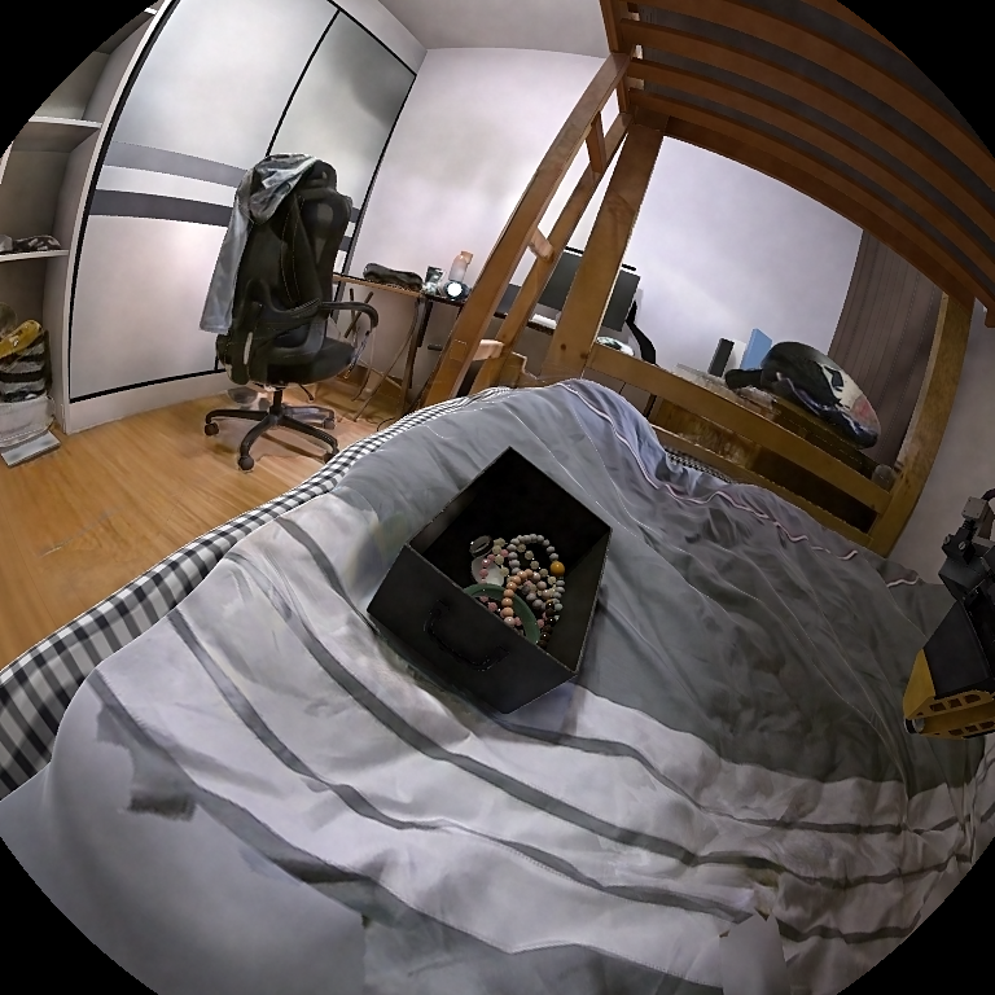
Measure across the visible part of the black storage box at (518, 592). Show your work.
Real span ≈ 12.5 cm
Endpoints: (428, 520), (585, 646)
Span in pixels = √((585 − 428)² + (646 − 520)²) = 201 px
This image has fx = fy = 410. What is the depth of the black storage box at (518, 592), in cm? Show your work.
Distance from the camera = focal length × real span ÷ span in pixels = 410 × 12.5 ÷ 201 = 25.5 cm
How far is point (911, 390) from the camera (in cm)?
93.2
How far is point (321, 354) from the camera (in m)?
1.347
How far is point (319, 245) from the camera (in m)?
1.102
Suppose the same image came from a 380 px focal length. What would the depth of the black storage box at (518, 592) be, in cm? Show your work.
Distance from the camera = focal length × real span ÷ span in pixels = 380 × 12.5 ÷ 201 = 23.6 cm
